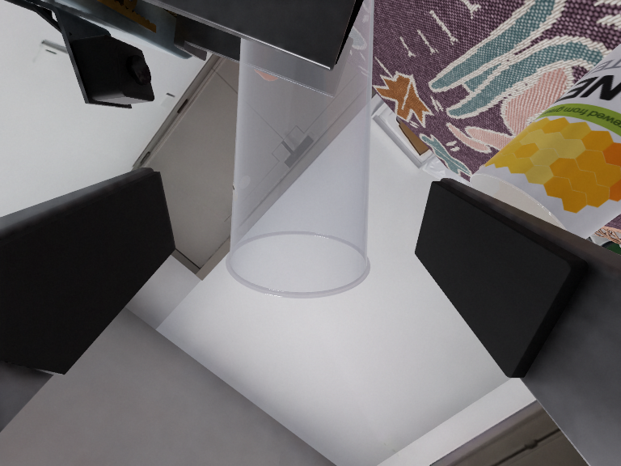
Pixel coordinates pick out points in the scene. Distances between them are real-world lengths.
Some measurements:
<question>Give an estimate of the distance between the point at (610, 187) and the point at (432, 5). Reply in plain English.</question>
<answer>About 23.5 centimeters.</answer>
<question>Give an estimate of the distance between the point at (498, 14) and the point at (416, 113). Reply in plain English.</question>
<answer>About 26.2 centimeters.</answer>
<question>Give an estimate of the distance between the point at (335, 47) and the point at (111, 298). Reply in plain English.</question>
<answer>About 9.5 centimeters.</answer>
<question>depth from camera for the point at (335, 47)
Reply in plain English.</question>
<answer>8.3 centimeters, roughly.</answer>
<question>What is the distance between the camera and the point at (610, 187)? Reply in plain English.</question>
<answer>The point at (610, 187) sits about 10.8 centimeters away.</answer>
